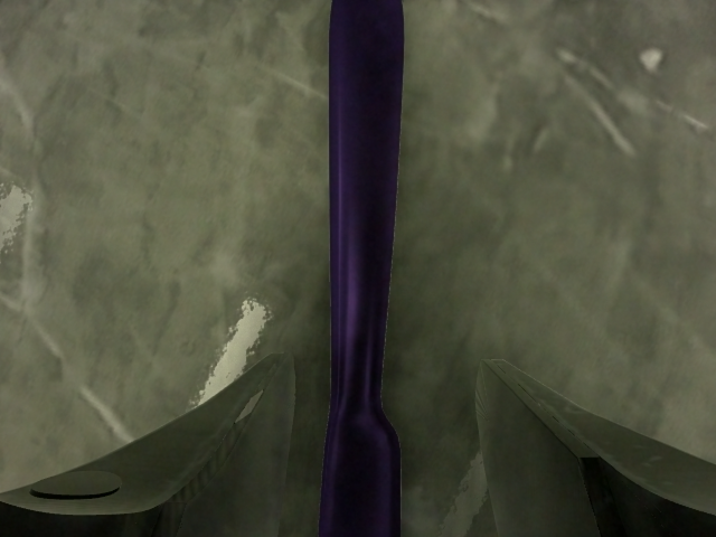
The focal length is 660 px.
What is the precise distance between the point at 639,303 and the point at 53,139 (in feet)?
0.46

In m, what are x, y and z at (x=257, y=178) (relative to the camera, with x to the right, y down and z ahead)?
(-0.023, -0.021, 0.152)

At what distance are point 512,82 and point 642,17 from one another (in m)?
0.04

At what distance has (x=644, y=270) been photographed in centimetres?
15.4

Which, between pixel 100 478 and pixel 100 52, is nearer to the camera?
pixel 100 478

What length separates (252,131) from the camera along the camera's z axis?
153 millimetres

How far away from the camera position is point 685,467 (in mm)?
71

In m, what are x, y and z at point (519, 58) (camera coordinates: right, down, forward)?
(0.038, -0.050, 0.156)

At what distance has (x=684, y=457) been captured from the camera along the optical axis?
7.4 centimetres

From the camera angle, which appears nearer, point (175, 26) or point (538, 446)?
point (538, 446)

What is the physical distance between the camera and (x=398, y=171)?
0.503 feet

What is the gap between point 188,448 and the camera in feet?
0.26

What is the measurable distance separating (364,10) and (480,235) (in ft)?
0.19

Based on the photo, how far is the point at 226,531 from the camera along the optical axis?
0.250 feet

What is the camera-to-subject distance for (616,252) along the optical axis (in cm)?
15.4

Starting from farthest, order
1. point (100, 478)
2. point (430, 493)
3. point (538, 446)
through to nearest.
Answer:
point (430, 493) → point (538, 446) → point (100, 478)

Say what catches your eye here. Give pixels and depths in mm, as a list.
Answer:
- purple knife (361, 469): 147 mm

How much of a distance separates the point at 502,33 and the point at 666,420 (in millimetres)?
98
